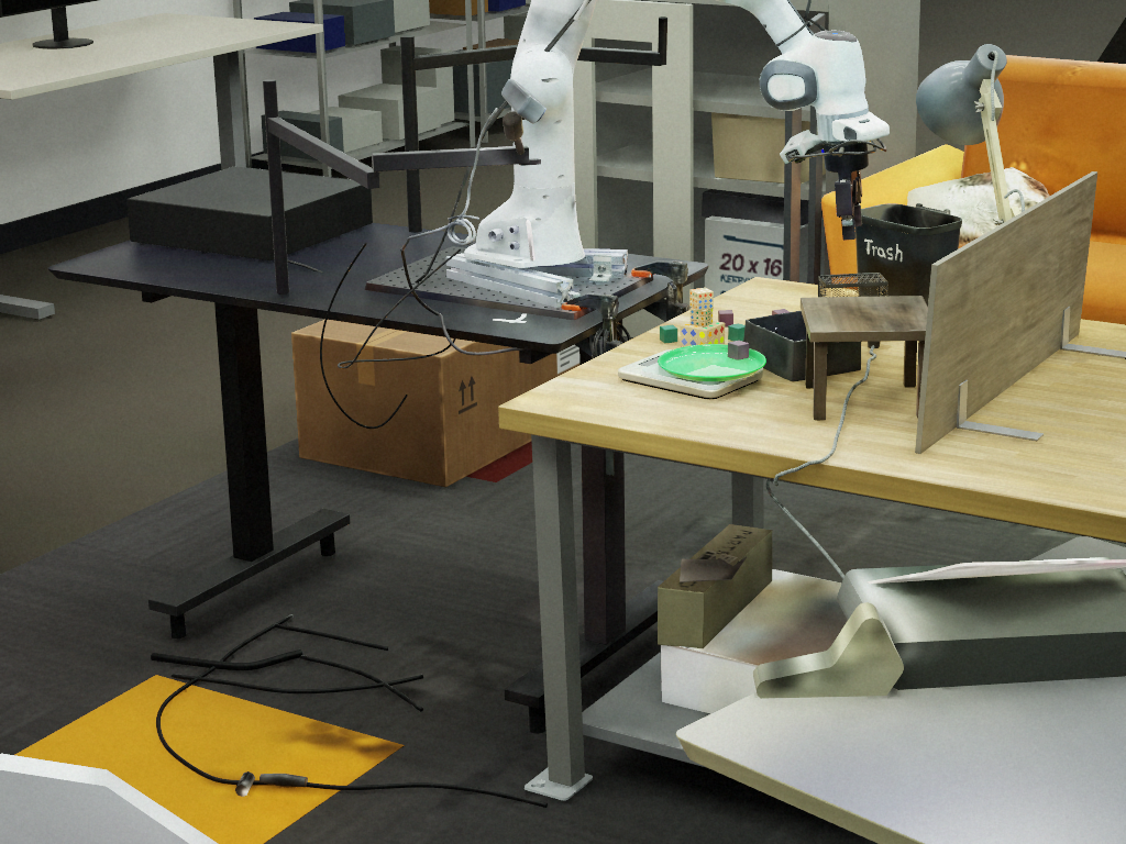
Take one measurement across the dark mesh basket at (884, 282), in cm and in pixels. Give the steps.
Actual span: about 12.3 cm
Edge pixels: (818, 284), (888, 284)
Span in pixels = 888 - 818 = 70 px
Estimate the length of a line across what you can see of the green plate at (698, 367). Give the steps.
Actual span: about 17.6 cm
Edge pixels: (657, 362), (765, 362)
Span in pixels = 765 - 657 = 108 px
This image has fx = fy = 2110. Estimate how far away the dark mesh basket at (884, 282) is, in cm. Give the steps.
Depth = focal length * actual span / span in pixels = 2110 * 12.3 / 70 = 370.8 cm
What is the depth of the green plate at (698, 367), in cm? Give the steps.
Depth = focal length * actual span / span in pixels = 2110 * 17.6 / 108 = 343.9 cm
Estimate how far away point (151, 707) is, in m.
4.00
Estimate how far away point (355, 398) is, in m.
5.17
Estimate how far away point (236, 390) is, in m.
4.31
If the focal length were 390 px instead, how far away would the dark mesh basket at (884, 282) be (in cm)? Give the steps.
Depth = focal length * actual span / span in pixels = 390 * 12.3 / 70 = 68.5 cm
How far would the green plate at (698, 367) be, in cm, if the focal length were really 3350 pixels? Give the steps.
Depth = focal length * actual span / span in pixels = 3350 * 17.6 / 108 = 545.9 cm
